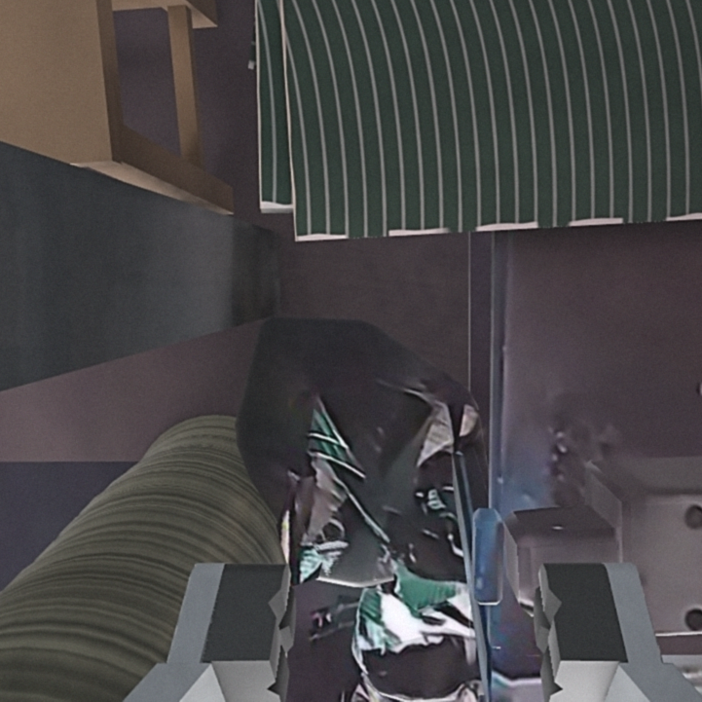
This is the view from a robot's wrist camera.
Does the TCP fall short of the green striped sheet located at (273, 196) after 170 mm along its heading?
Answer:
yes
My fingers vs the green striped sheet located at (273, 196): how far apart, left to right, in mm? Digits only. Use signs: + is right.
Answer:
-78
The spot at pixel (402, 209): nearer than 540 mm to the end effector's fingertips?
Answer:
yes
Which way must you shift to be aligned with the spot at pixel (615, 216): left or right?
Answer:
right
Quick check: fingertips to the spot at pixel (615, 216), along the approach axis, how far, in mm? Digits only.
Answer:
277
